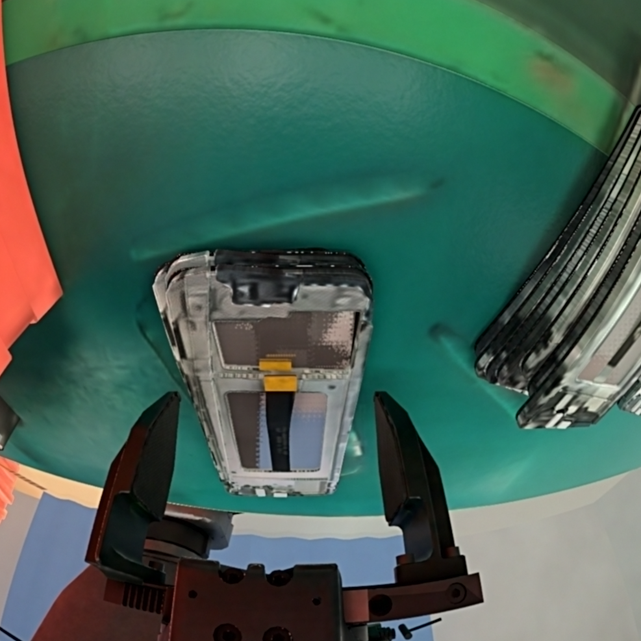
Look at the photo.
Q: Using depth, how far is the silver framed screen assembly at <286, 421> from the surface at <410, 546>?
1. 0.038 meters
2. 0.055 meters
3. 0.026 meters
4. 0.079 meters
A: 4
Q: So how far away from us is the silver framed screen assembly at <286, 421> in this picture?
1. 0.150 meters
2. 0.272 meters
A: 1
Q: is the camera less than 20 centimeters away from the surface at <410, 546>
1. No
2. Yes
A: 2
